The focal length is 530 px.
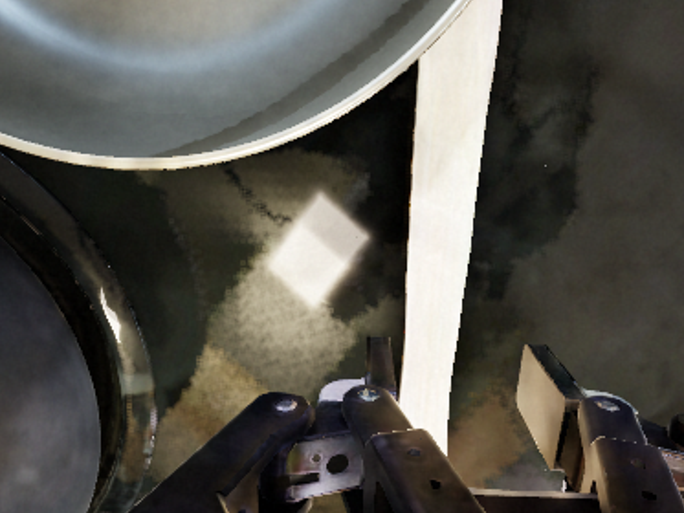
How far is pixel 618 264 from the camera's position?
7.95 inches

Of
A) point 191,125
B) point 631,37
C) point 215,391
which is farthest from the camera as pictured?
point 215,391

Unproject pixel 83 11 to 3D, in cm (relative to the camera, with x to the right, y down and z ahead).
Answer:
(-7.8, -7.3, 17.4)

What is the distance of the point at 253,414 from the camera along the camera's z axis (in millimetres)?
109

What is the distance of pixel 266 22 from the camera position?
0.564 feet

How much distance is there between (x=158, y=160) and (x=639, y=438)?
0.130 meters

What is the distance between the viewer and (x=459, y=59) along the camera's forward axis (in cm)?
17.9

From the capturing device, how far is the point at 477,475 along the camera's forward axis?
0.734 feet

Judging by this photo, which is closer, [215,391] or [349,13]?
[349,13]

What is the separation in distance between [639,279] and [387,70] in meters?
0.136

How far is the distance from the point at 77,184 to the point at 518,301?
17.2cm

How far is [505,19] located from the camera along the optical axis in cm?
18.7

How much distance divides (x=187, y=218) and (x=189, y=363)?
0.060 metres

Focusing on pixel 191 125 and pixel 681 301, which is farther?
pixel 681 301

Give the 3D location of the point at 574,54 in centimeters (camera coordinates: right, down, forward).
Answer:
(8.1, -6.9, 18.8)

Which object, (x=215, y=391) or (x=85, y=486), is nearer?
(x=85, y=486)

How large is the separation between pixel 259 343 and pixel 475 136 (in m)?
0.114

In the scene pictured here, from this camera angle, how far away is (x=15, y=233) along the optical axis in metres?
0.243

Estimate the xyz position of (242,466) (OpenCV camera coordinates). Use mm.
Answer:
(-18, 38, 92)

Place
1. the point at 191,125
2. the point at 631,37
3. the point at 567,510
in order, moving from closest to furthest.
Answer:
1. the point at 567,510
2. the point at 191,125
3. the point at 631,37

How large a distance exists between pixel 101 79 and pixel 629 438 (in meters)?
0.174

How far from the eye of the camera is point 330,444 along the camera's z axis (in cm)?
11.1

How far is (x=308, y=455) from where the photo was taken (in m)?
0.111
